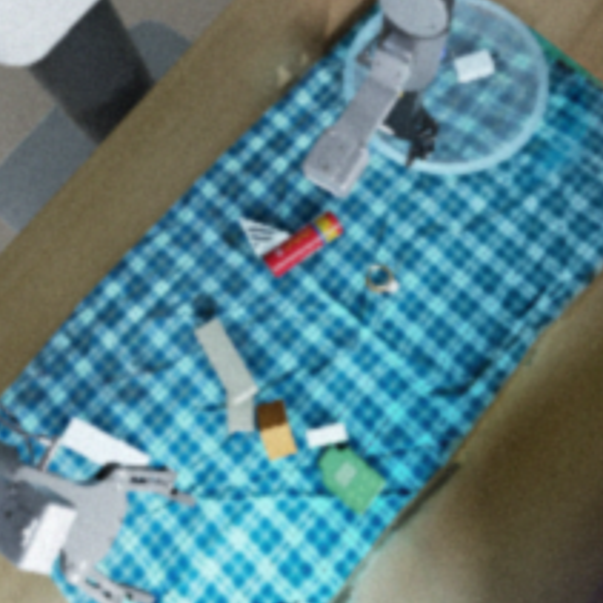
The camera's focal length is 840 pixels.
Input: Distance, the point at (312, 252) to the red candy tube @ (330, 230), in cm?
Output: approx 3.2 centimeters
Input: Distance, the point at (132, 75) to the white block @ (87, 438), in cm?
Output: approx 43.6 centimeters
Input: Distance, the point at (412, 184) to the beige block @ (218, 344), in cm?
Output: approx 27.4 centimeters
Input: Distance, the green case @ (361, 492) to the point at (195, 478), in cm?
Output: approx 16.7 centimeters
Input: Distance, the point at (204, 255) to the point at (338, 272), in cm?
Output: approx 15.0 centimeters
